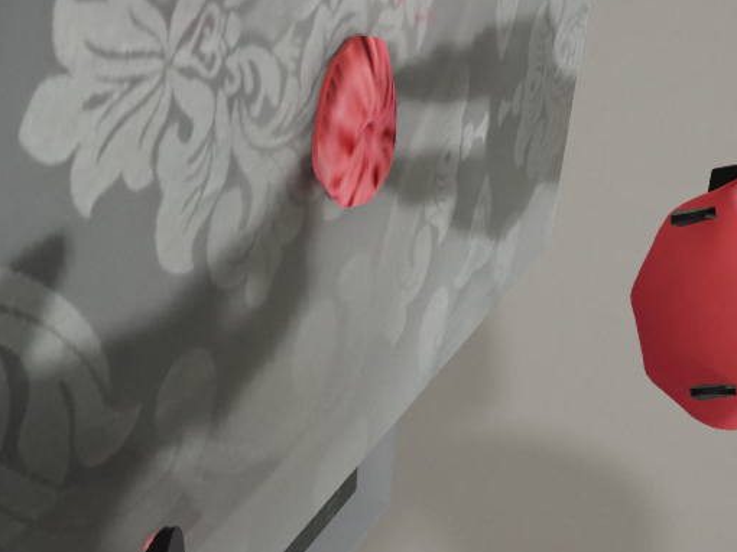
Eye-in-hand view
<question>How far from the camera would you say the spot at pixel 367,94 is?</question>
<answer>33.1 centimeters</answer>
<question>How far from the camera would you say the coral rosette at pixel 363,138 is?</question>
<answer>34.2 centimeters</answer>
<question>How far from the camera would you say the spot at pixel 383,106 is?</question>
<answer>34.2 centimeters</answer>
<question>How far from the camera would you say the spot at pixel 370,67 is?</question>
<answer>33.1 centimeters</answer>
<question>How far from the camera would you say the spot at pixel 659,299 is?</question>
<answer>19.5 centimeters</answer>
